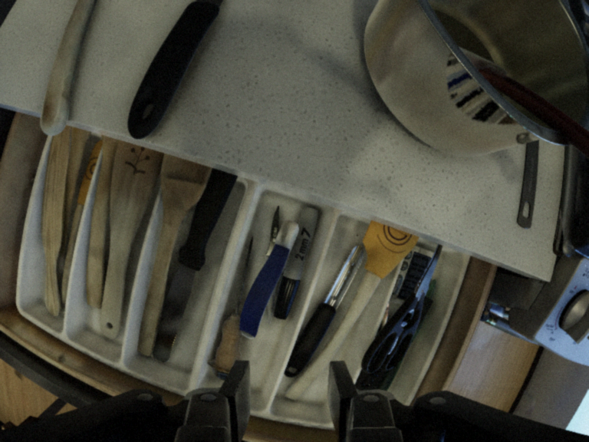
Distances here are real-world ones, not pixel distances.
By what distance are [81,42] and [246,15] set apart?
0.477ft

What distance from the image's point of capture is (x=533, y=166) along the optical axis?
223mm

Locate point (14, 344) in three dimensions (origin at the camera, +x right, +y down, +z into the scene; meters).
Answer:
(-0.358, 0.157, 0.238)

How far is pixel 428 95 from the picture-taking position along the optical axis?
0.496ft

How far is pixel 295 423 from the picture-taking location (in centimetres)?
32.0

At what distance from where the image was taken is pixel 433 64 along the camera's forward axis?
0.423ft

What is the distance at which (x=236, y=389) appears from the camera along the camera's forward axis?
0.087m

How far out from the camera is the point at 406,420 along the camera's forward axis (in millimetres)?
68

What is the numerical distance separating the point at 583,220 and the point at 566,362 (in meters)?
1.679

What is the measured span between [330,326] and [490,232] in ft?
0.750

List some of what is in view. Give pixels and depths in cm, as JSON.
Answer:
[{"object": "black scissors", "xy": [399, 330], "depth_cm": 32.5}, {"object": "black spatula", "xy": [162, 81], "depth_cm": 17.1}, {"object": "light wooden utensil", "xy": [182, 178], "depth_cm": 29.3}]

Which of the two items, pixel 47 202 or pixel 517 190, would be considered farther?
pixel 47 202

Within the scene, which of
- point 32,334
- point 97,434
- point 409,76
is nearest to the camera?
point 97,434

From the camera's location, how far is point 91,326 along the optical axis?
335mm

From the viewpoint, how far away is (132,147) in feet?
0.945

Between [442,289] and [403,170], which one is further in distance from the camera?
[442,289]

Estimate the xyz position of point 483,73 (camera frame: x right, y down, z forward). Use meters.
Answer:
(0.123, -0.096, 0.152)

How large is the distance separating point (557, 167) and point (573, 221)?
0.197 ft
